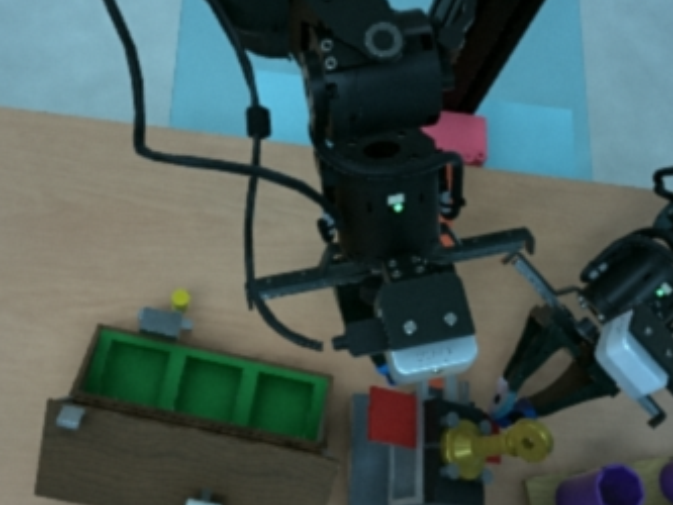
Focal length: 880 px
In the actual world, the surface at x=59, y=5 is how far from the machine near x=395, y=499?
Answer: ~129.5 cm
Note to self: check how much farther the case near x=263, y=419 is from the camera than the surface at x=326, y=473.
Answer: Something like 11.4 cm.
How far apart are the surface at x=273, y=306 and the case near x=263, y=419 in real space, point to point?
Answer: 9.2 cm
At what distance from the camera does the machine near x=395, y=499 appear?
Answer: Close to 59.3 cm.
